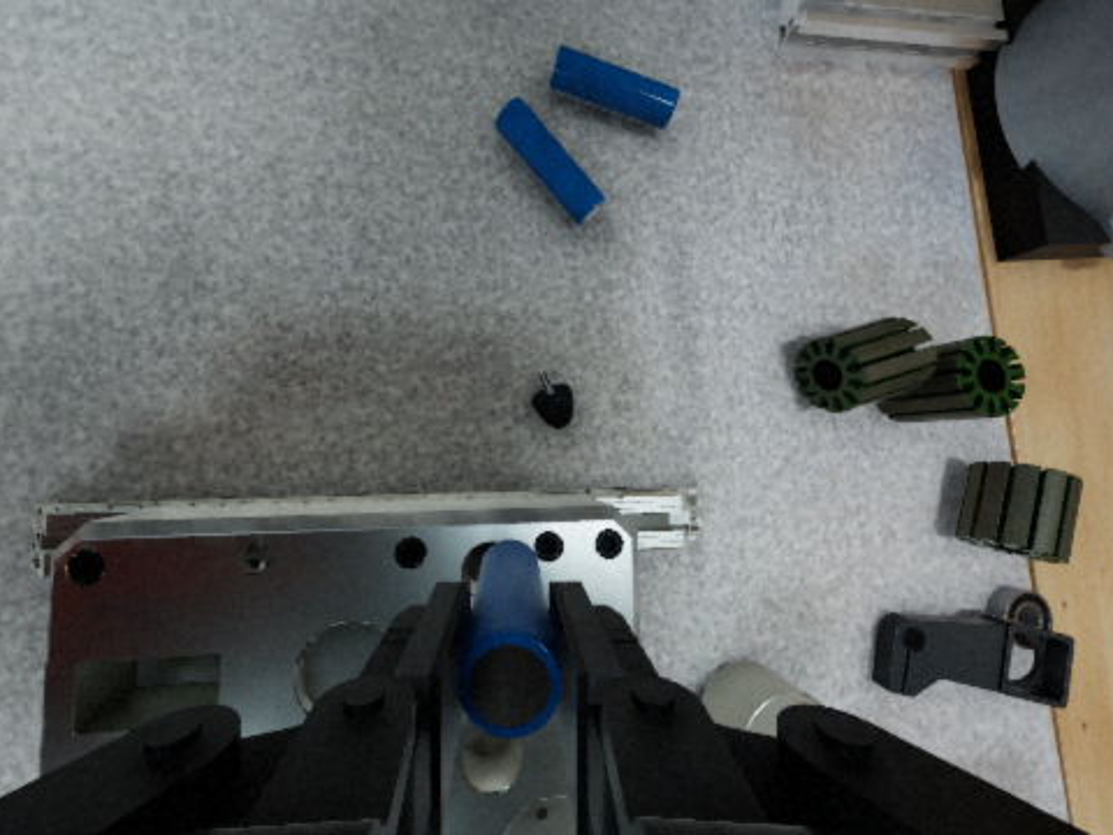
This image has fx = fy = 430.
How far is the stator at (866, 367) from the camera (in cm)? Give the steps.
True size ≈ 3.8 cm
Edges: (853, 327), (878, 400)
Apparent size = √((878 - 853)² + (400 - 327)²) = 77 px
Depth = focal length · true size / apparent size = 430 · 3.8 / 77 = 21.2 cm
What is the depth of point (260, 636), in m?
0.131
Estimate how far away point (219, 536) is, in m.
0.131
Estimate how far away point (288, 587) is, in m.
0.133
